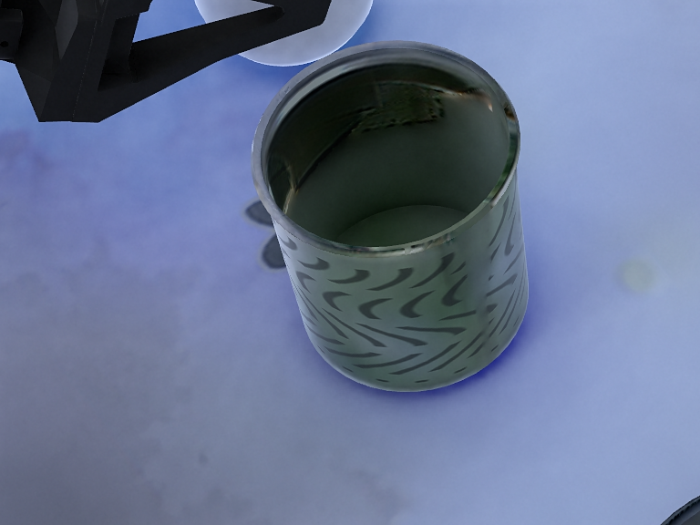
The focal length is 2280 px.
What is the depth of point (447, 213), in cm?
71.3
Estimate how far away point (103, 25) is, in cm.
63.0
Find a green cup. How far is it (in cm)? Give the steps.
Position in the image: (402, 281)
Edges: (379, 41), (398, 391)
Size in pixels = sqrt((398 - 379)^2 + (391 - 41)^2) = 351 px
Physical size ≈ 10.3 cm
Distance = focal length * physical size / size in pixels = 2280 * 10.3 / 351 = 66.9 cm
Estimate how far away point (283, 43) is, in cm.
73.4
